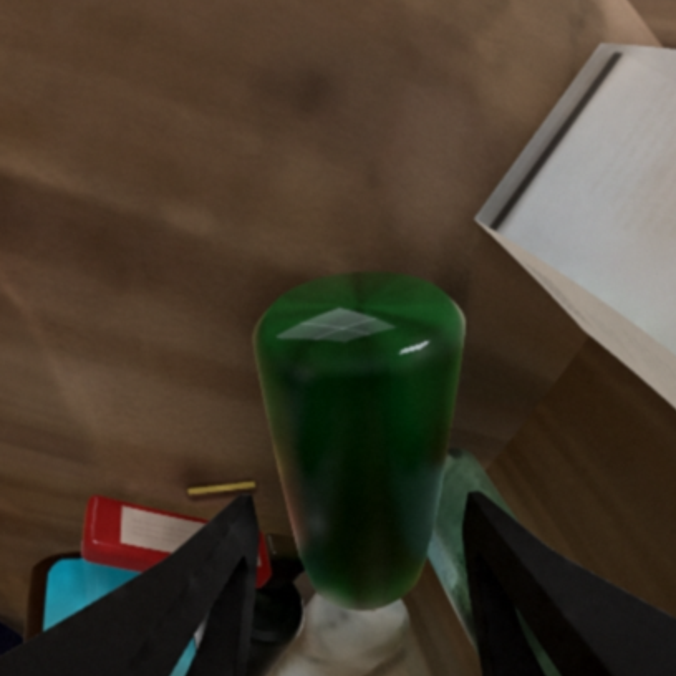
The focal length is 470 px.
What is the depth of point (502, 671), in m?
0.080
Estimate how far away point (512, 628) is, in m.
0.086
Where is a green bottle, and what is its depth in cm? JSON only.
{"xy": [332, 360], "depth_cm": 8.4}
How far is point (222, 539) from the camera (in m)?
0.080
